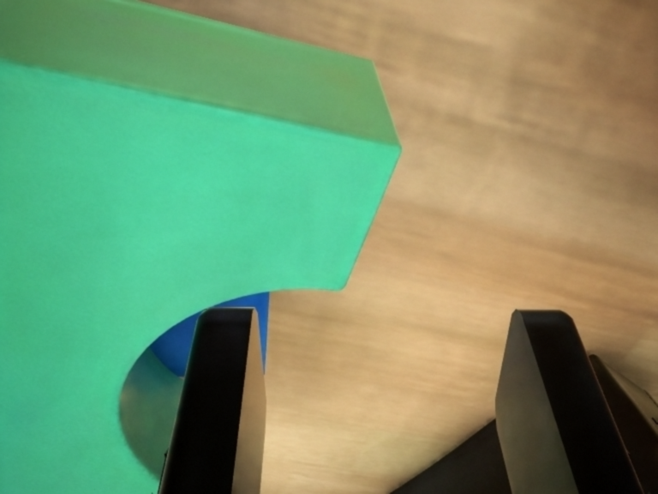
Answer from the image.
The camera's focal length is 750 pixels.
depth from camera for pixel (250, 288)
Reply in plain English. Depth: 0.149m.
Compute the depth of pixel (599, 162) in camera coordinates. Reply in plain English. About 0.228m from the camera.
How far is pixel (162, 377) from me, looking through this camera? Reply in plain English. Estimated at 0.209m.
